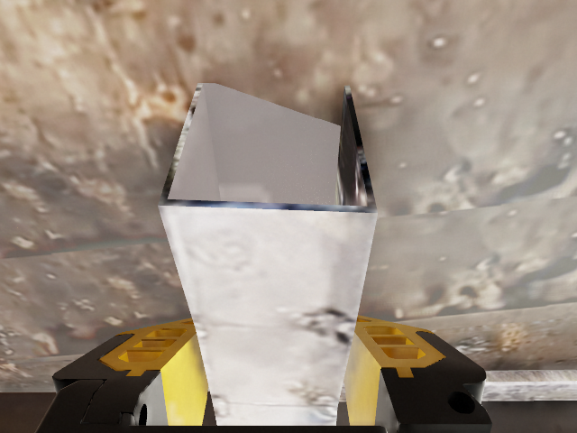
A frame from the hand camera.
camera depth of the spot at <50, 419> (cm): 8.7
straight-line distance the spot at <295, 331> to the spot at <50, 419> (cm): 6.2
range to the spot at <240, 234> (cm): 9.6
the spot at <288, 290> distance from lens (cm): 11.0
